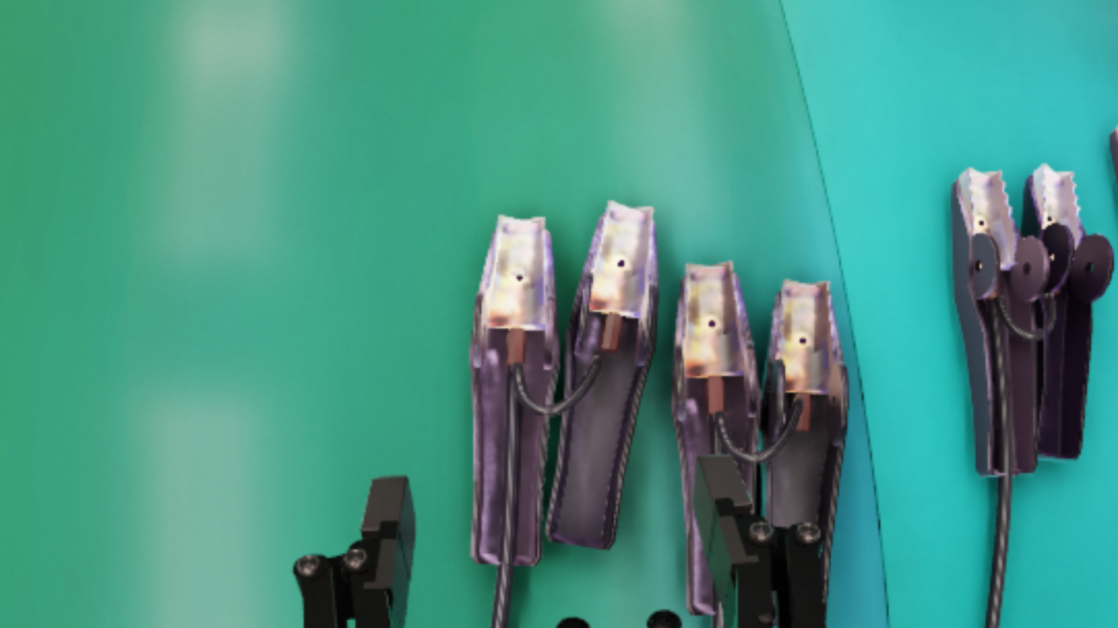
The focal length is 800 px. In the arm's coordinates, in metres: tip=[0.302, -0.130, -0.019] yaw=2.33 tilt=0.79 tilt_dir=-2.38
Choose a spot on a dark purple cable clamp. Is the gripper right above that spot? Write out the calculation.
Dark purple cable clamp: at (501, 403)
Where the gripper would land: (552, 502)
Error right in the image ≈ -0.015 m
Error up in the image ≈ 0.035 m
Image right, in the arm's axes = (cos(yaw), sin(yaw)) = (cos(2.33), sin(2.33)) = (-0.688, 0.725)
Image up, in the arm's axes = (-sin(yaw), cos(yaw)) = (-0.725, -0.688)
Move = error right × image right + error up × image up = -0.015 × (-0.688, 0.725) + 0.035 × (-0.725, -0.688) = (-0.015, -0.035) m
New position = tip + move = (0.302, -0.130) + (-0.015, -0.035) = (0.287, -0.165) m
Distance to move = √((-0.015)² + (-0.035)²) = 0.038 m
Lined up (within 0.02 m)? 0.038 ≥ 0.02, so no
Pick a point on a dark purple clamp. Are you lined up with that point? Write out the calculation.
Dark purple clamp: at (1019, 377)
Where the gripper would land: (552, 502)
Error right in the image ≈ 0.176 m
Error up in the image ≈ 0.027 m
Image right, in the arm's axes = (cos(yaw), sin(yaw)) = (cos(2.33), sin(2.33)) = (-0.688, 0.725)
Image up, in the arm's axes = (-sin(yaw), cos(yaw)) = (-0.725, -0.688)
Move = error right × image right + error up × image up = 0.176 × (-0.688, 0.725) + 0.027 × (-0.725, -0.688) = (-0.141, 0.109) m
New position = tip + move = (0.302, -0.130) + (-0.141, 0.109) = (0.161, -0.021) m
Distance to move = √((-0.141)² + 0.109²) = 0.178 m
Lined up (within 0.02 m)? 0.178 ≥ 0.02, so no
